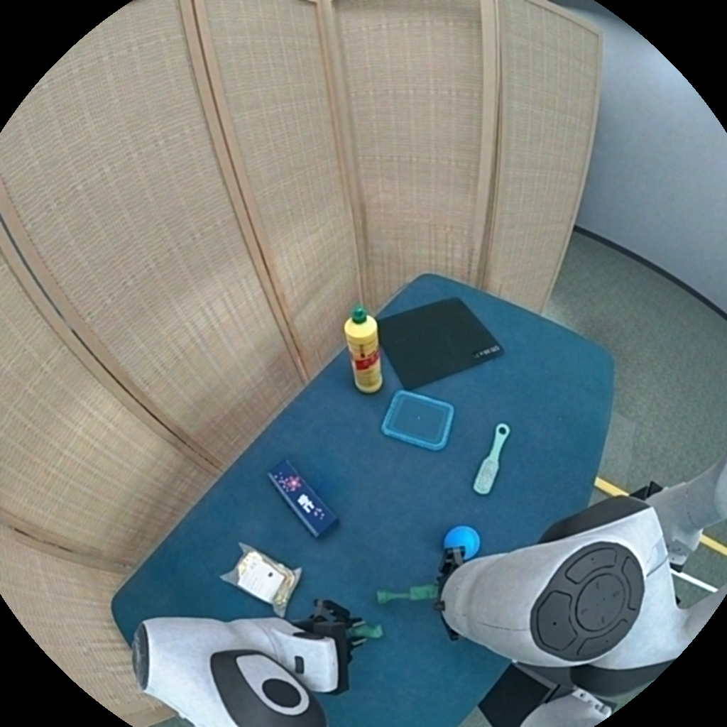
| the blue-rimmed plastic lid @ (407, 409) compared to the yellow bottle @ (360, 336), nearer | The yellow bottle |
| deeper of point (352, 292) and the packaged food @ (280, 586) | Point (352, 292) |
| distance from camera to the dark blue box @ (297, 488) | 51.7 centimeters |
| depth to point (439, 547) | 45.5 centimeters |
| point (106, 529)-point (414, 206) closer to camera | Point (106, 529) |
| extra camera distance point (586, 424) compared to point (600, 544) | 46.2 centimeters |
